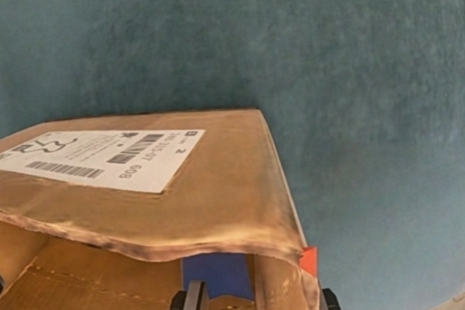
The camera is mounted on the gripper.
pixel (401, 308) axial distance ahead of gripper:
0.124 m
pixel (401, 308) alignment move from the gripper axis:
0.270 m right, 0.276 m down
